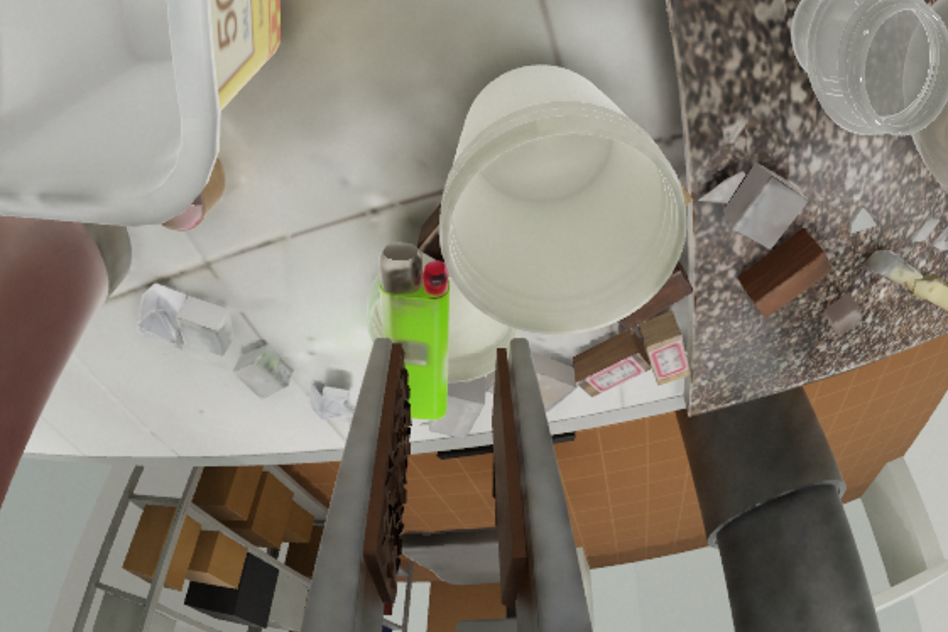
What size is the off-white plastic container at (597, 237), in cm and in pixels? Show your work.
Real size ≈ 6.1 cm
Edge pixels: (527, 331), (602, 93)
Size in pixels = sqrt((602 - 527)^2 + (331 - 93)^2) = 250 px
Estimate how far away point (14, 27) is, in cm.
7.8
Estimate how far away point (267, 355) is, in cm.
21.5
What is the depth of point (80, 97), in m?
0.107
